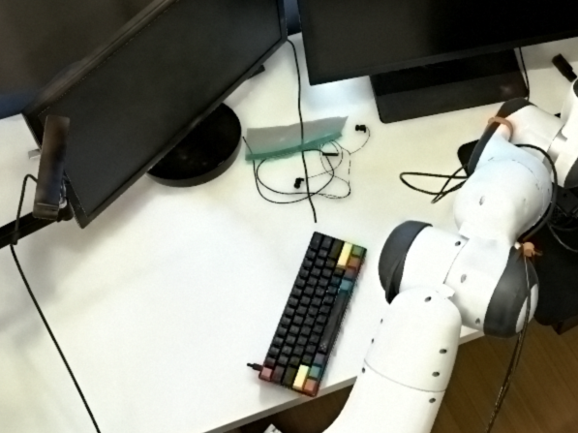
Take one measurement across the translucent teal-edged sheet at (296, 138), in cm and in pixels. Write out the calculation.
True span ≈ 18.5 cm
Endpoints: (246, 145), (340, 133)
Span in pixels = √((340 − 246)² + (145 − 133)²) = 95 px
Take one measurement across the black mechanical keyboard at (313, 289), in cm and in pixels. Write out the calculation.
True span ≈ 28.6 cm
Endpoints: (279, 386), (332, 237)
Span in pixels = √((332 − 279)² + (386 − 237)²) = 158 px
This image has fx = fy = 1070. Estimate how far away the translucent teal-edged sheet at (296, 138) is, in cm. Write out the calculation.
Distance from the camera = focal length × true span ÷ span in pixels = 1070 × 18.5 ÷ 95 = 208.4 cm
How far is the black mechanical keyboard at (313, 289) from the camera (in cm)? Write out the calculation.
Distance from the camera = focal length × true span ÷ span in pixels = 1070 × 28.6 ÷ 158 = 193.7 cm
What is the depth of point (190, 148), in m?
2.039
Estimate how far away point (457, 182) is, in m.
2.058
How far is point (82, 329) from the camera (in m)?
1.873
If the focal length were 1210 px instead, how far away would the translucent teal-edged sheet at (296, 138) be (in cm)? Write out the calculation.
Distance from the camera = focal length × true span ÷ span in pixels = 1210 × 18.5 ÷ 95 = 235.6 cm
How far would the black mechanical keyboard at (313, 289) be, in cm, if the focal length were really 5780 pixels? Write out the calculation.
Distance from the camera = focal length × true span ÷ span in pixels = 5780 × 28.6 ÷ 158 = 1046.3 cm
